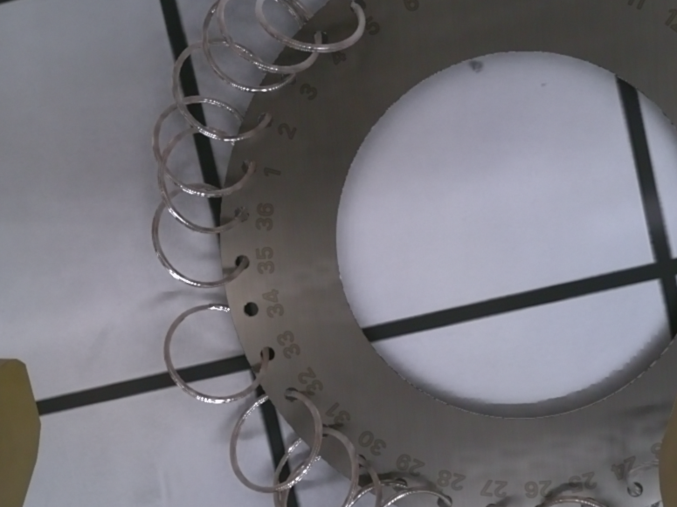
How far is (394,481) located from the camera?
7.77 inches

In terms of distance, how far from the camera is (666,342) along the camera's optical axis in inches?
7.76

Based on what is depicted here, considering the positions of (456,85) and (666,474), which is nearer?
(666,474)

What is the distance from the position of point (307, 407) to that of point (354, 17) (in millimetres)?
92

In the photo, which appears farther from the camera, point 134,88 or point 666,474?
point 134,88

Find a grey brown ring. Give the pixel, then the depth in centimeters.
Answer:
(308, 166), 19.5 centimeters

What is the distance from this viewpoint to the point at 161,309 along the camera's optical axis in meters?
0.205

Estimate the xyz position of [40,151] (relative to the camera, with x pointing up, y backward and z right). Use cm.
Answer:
(2.5, -20.5, -7.3)

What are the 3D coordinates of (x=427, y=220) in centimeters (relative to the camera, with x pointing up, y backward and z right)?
(0.8, -19.9, 2.1)

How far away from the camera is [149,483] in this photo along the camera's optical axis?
208 mm

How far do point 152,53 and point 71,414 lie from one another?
0.091m

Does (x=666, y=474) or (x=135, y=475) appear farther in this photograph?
(x=135, y=475)

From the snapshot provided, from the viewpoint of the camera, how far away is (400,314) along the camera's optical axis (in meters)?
0.201

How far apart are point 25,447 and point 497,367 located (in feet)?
0.417

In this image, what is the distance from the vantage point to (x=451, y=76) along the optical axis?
197mm

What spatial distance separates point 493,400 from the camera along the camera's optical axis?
20.1 centimetres

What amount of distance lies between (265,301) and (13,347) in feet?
0.216

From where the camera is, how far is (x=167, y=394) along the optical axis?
206mm
